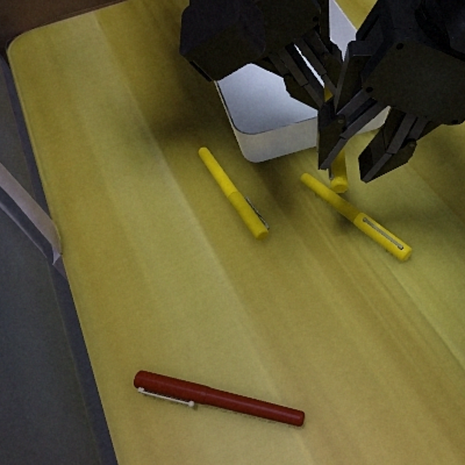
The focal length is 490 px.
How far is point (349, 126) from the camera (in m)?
0.351
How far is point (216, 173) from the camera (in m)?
0.514
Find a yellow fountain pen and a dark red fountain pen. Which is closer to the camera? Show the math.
Yellow fountain pen: pixel (224, 185), depth ≈ 50.3 cm
Dark red fountain pen: pixel (229, 401), depth ≈ 37.6 cm
Compare the depths: 37.6 < 50.3
Closer: dark red fountain pen
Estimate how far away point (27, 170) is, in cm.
56.1
